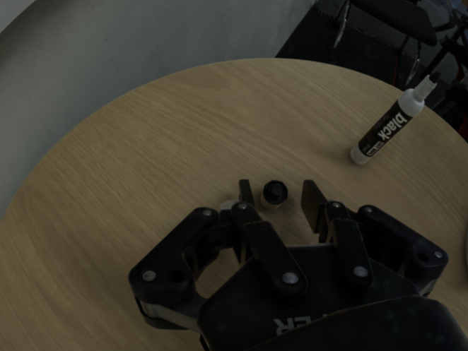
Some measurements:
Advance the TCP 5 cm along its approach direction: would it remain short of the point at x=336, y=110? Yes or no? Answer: yes
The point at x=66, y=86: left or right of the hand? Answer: left
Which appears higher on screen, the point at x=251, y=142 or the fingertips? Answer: the point at x=251, y=142
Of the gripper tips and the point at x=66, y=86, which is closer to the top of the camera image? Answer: the point at x=66, y=86
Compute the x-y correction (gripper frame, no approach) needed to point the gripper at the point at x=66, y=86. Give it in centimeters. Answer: left: 23.3, up: 8.8
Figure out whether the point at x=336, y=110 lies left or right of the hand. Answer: right
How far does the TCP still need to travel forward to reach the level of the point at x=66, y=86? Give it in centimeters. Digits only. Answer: 10.6
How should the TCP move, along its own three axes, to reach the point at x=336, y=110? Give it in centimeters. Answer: right: 7.3, up: 5.3, forward: 7.6
